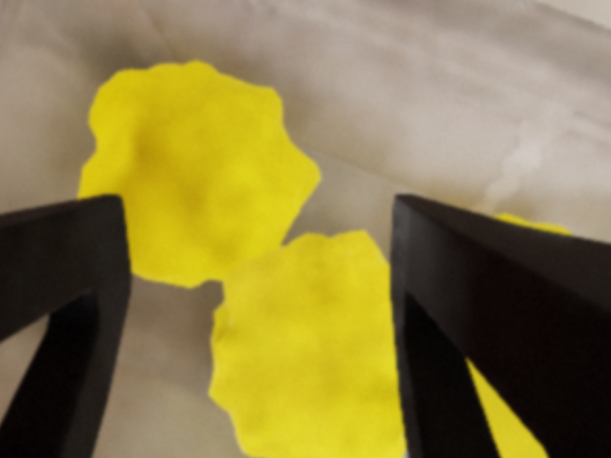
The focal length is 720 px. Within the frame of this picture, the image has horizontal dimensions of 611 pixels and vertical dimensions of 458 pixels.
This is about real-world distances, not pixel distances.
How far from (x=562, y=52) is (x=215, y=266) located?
0.225ft

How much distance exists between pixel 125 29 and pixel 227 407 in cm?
7.4

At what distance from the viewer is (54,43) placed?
133 mm

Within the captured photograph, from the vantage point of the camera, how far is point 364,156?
14.3 centimetres

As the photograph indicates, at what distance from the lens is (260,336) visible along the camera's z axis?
0.414 ft

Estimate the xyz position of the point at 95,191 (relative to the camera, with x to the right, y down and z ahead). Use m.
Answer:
(-0.038, -0.007, 0.130)

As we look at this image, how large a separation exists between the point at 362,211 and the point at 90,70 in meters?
0.061

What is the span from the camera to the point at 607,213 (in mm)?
133

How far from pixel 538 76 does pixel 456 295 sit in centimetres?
6.6

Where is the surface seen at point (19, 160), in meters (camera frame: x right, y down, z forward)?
(-0.053, -0.013, 0.135)

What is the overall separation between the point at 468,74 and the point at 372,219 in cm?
4.3

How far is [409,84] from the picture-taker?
121 mm

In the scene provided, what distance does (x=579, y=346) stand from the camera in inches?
1.40

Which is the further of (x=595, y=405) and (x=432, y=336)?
(x=432, y=336)

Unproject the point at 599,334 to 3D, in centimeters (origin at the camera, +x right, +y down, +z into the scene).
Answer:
(1.3, 0.5, 3.3)

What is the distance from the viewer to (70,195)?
146mm

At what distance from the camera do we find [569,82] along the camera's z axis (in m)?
0.112

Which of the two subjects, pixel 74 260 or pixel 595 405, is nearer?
pixel 595 405

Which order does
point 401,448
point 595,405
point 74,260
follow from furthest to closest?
point 401,448 > point 74,260 > point 595,405

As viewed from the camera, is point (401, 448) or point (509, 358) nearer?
point (509, 358)

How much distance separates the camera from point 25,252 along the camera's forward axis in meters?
0.066

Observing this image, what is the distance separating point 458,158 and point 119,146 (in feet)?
0.201

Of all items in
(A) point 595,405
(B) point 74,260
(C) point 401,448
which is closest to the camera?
(A) point 595,405
